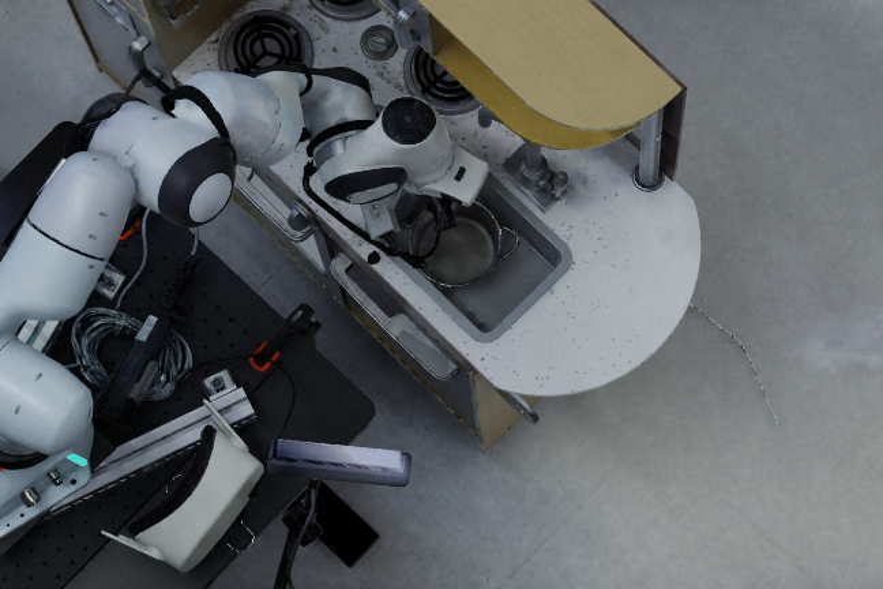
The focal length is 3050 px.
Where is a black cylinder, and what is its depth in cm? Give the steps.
Position in the image: (120, 393)
Edge pixels: (109, 423), (197, 257)
Size in the image = sqrt((197 - 109)^2 + (423 - 257)^2) = 188 px
Real size: about 25.4 cm
Depth = focal length * real size / size in the image = 3050 * 25.4 / 188 = 412.1 cm
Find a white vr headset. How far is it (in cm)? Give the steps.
Position in the image: (217, 502)
Edge pixels: (146, 554), (238, 435)
Size in the image = sqrt((238 - 146)^2 + (554 - 435)^2) = 150 px
Real size: about 19.2 cm
Depth = focal length * real size / size in the image = 3050 * 19.2 / 150 = 390.4 cm
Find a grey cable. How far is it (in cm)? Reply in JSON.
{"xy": [121, 318], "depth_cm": 407.5}
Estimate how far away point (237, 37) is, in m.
4.328
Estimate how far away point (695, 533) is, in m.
4.731
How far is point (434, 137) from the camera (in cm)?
397.3
